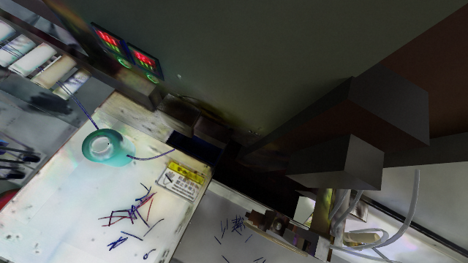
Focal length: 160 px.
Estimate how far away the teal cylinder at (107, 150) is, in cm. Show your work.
Real size ≈ 5.3 cm
Opposite edges: (104, 164), (113, 130)
Size in the image = √((113 - 104)² + (164 - 130)²) = 35 px
Depth = focal length × real size / size in the image = 160 × 5.3 / 35 = 24.2 cm
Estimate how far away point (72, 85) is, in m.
0.29
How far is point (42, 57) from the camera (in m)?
0.28
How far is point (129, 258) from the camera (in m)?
0.26
